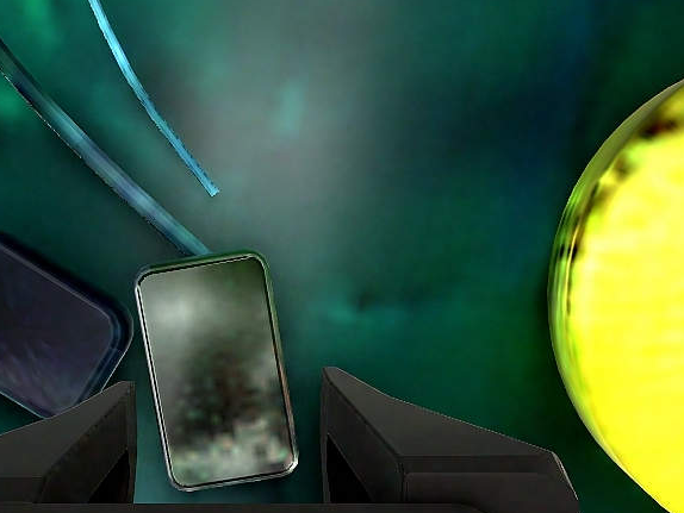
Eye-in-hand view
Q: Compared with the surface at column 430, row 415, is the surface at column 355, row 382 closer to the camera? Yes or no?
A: no
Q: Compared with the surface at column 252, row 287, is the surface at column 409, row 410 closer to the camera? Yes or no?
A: yes
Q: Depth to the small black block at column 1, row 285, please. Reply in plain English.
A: I'd say 20.1 cm.
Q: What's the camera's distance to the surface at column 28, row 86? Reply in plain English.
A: Approximately 20.8 cm.
